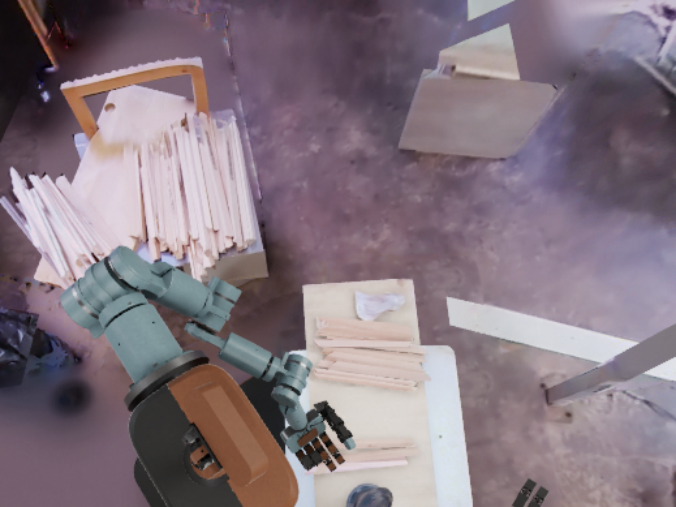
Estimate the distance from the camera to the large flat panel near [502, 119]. 2.39m
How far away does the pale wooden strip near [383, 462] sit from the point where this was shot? 1.80m
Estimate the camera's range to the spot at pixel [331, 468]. 1.74m
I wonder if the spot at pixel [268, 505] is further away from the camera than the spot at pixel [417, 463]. no
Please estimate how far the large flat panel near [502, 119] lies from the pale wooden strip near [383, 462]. 1.30m
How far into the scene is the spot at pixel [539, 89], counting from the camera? 2.22m
